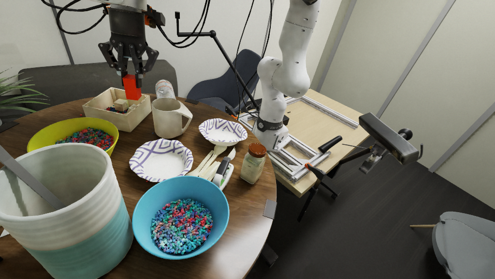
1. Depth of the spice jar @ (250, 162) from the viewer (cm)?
That's 54.1 centimetres.
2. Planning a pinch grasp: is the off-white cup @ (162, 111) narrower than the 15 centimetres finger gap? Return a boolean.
True
